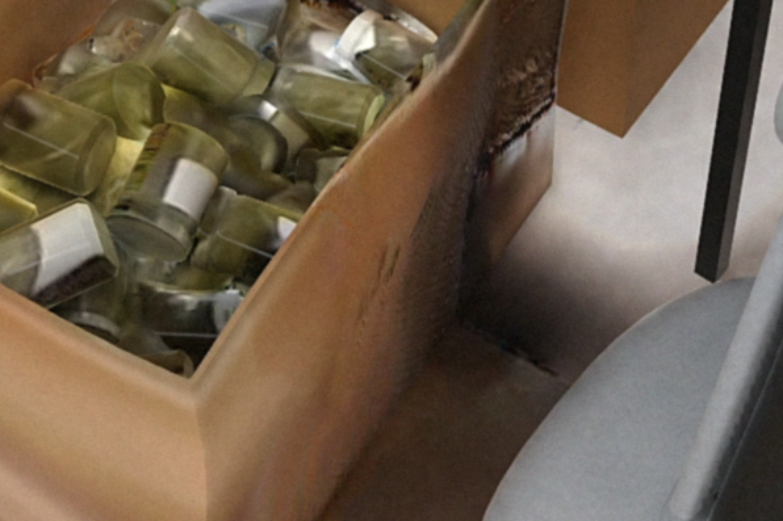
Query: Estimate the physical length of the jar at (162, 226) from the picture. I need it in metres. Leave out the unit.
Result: 0.14
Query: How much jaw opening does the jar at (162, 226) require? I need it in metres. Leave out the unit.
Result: 0.08
